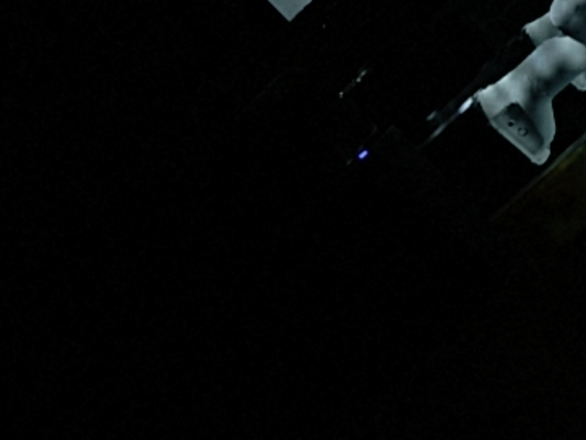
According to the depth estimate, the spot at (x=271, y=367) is 4.8 m from the camera.
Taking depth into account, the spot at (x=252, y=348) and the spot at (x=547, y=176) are 1.4 m apart.
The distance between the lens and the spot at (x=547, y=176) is 5.8 m.
